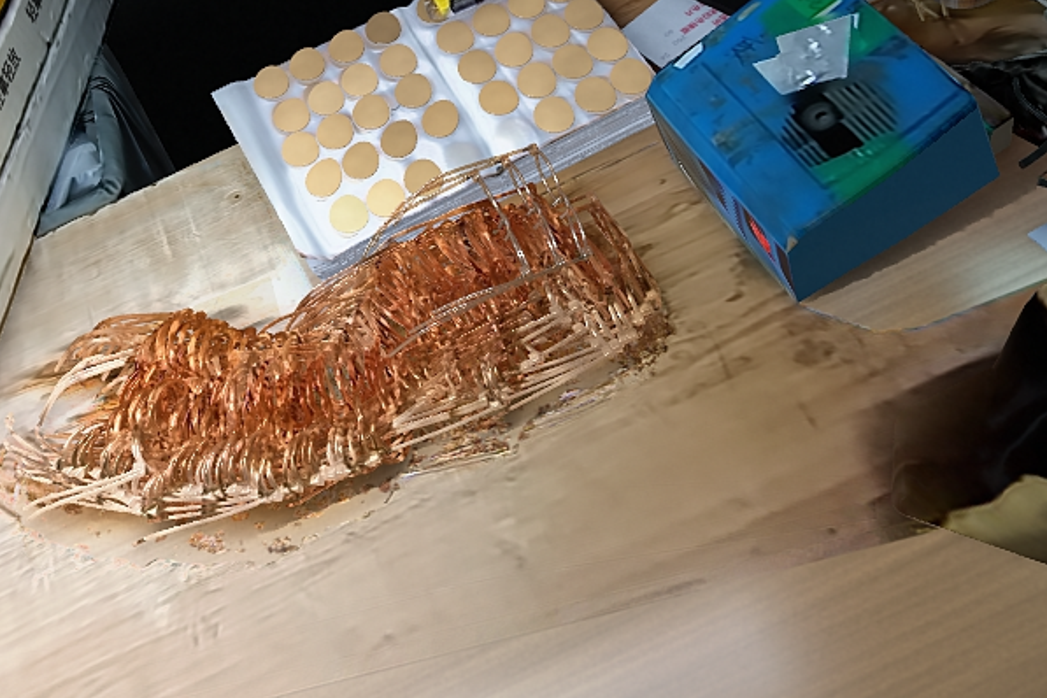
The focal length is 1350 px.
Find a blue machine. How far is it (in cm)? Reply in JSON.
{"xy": [795, 163], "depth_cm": 110.9}
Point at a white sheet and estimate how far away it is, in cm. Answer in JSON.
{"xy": [286, 181], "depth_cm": 130.4}
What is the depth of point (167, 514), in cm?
118.2
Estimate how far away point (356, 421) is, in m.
1.172
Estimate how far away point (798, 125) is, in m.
1.123
